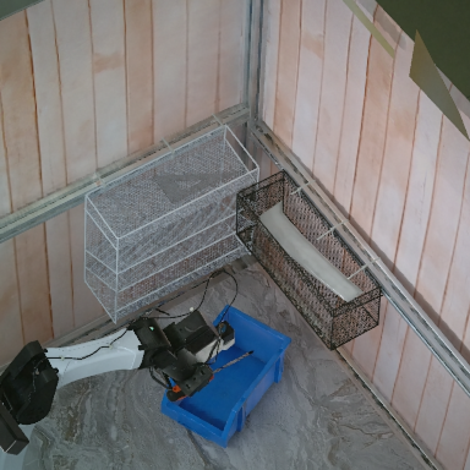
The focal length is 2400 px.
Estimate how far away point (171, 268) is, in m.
4.95
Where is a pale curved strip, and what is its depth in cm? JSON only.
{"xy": [333, 278], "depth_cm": 448.1}
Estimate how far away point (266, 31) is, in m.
4.45
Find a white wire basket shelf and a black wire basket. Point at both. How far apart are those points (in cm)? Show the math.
White wire basket shelf: pixel (120, 252), depth ≈ 470.9 cm
Black wire basket: pixel (335, 313), depth ≈ 444.5 cm
Offset across the image ≈ 43.5 cm
Depth offset = 470.9 - 444.5 = 26.4 cm
Straight-line distance = √(offset across the image² + depth offset²) = √(43.5² + 26.4²) = 50.9 cm
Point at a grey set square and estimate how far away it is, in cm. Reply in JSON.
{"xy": [162, 181], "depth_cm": 456.6}
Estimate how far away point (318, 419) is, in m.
4.73
